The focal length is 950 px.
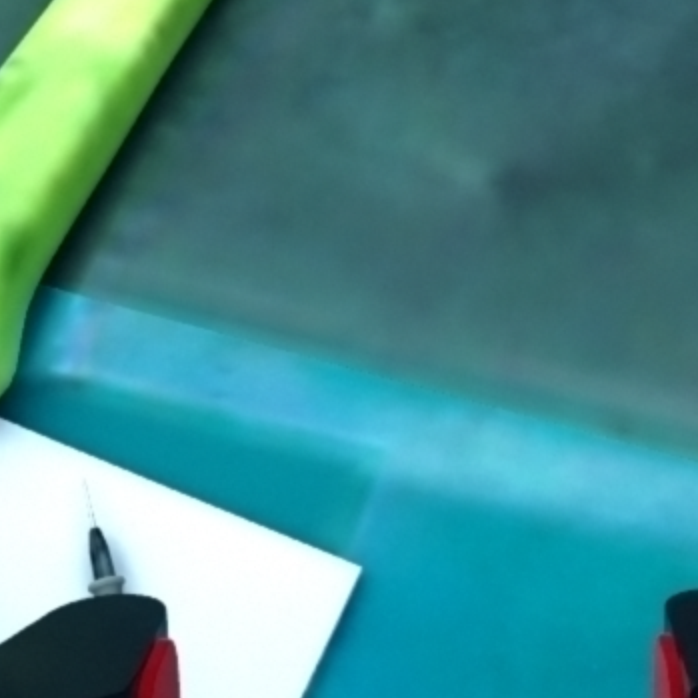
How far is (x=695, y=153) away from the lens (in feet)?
1.396

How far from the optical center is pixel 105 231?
1.411 ft

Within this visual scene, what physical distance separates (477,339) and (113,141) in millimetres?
179

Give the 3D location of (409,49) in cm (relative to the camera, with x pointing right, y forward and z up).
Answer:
(3.0, 46.4, 14.4)

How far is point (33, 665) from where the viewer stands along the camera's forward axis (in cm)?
17.9

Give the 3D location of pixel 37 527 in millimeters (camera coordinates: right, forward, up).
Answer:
(-115, 365, -67)

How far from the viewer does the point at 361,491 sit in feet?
1.200

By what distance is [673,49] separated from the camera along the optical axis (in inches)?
17.84

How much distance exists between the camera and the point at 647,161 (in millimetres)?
426

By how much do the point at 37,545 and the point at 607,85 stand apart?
0.320 meters

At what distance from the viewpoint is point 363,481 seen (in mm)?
367

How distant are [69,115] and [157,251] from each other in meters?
0.064

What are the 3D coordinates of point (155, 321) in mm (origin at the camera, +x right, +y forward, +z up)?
(-79, 406, 11)

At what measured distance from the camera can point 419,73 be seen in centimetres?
45.7

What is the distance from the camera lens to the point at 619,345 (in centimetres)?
38.6
